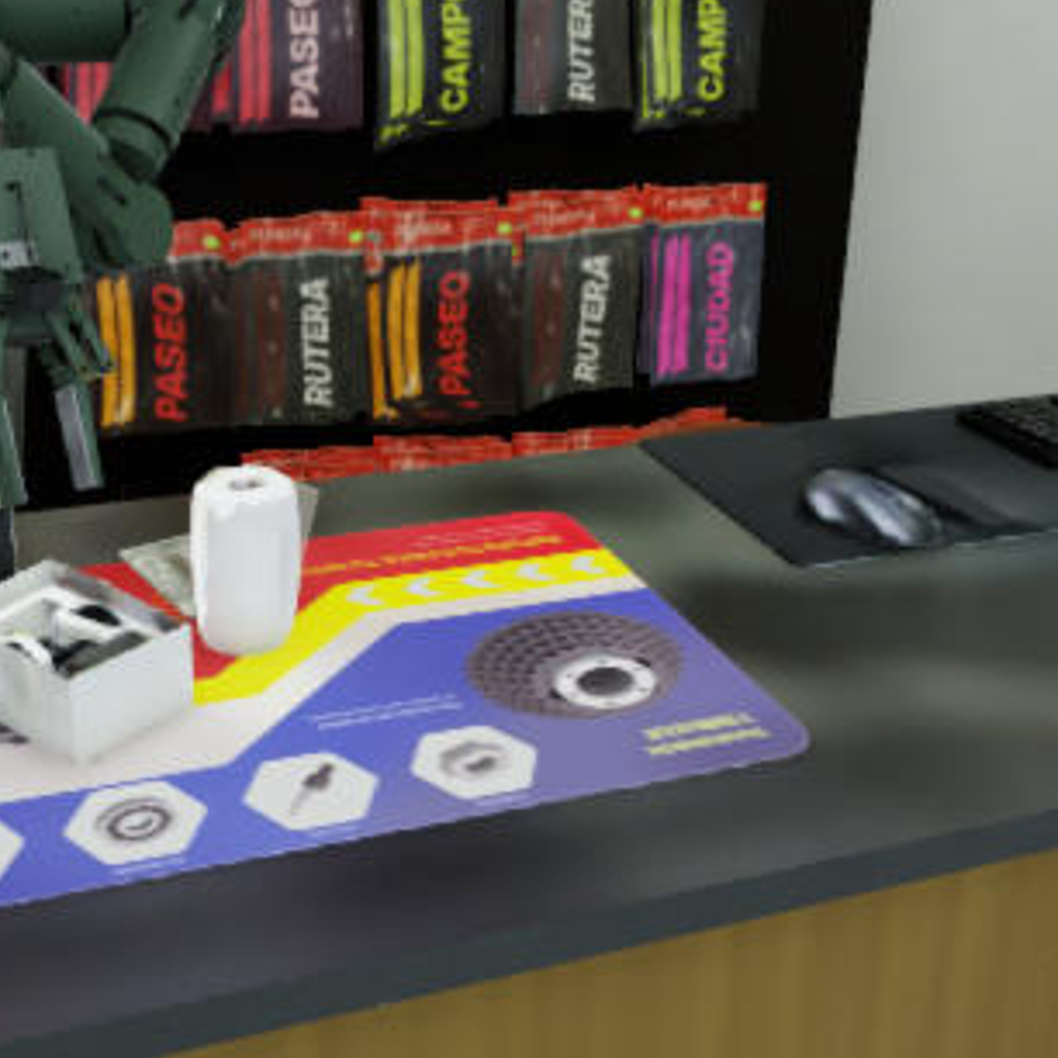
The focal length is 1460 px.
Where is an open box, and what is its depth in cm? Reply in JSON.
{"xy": [70, 717], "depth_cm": 87.2}
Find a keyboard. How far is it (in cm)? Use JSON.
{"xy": [1035, 440], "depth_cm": 138.4}
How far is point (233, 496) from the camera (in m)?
0.981
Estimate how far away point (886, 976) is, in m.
0.907
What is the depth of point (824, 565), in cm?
116.4
